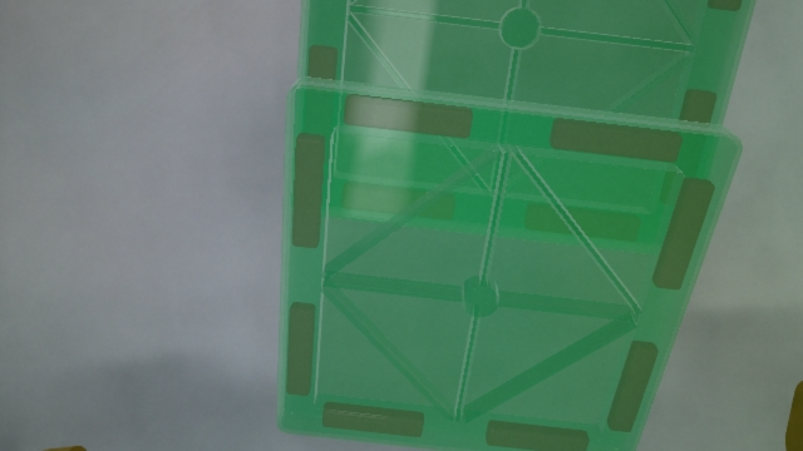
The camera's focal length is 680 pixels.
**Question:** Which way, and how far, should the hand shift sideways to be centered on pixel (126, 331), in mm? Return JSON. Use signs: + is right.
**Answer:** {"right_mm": -62}

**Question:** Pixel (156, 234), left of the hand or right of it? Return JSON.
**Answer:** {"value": "left"}

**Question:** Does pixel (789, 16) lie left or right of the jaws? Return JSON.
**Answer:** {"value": "right"}

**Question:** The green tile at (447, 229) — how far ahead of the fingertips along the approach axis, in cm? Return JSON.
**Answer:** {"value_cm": 3.5}

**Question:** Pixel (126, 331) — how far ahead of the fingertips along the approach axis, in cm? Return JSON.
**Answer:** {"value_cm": 4.7}

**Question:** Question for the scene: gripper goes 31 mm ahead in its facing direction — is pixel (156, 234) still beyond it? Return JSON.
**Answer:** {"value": true}

